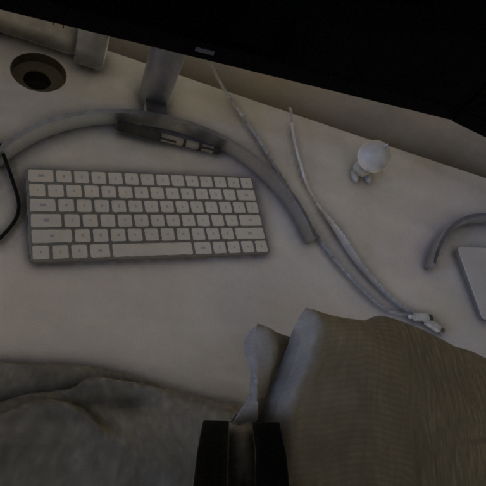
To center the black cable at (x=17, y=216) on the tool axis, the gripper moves 23.3 centimetres to the left and 6.4 centimetres up.
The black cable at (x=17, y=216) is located 44.6 centimetres from the end effector's fingertips.
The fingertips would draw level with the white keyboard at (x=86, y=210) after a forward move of 41.0 centimetres.
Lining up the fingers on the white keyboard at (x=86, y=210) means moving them 17.2 centimetres to the left and 6.9 centimetres up.
